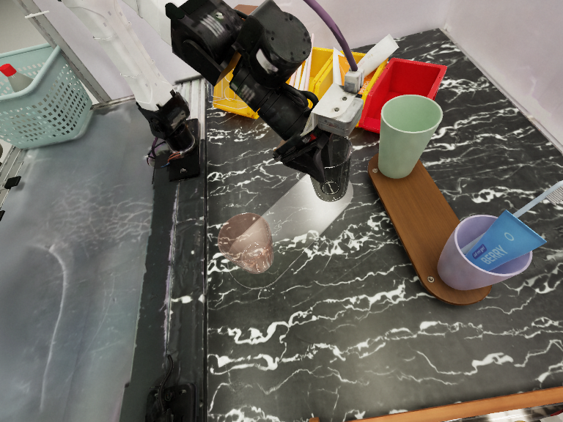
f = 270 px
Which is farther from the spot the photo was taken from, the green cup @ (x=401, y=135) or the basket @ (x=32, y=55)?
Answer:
The basket
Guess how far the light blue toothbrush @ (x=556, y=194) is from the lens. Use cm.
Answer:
Approx. 27.5 centimetres
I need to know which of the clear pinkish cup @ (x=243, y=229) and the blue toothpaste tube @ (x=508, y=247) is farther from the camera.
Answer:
The clear pinkish cup
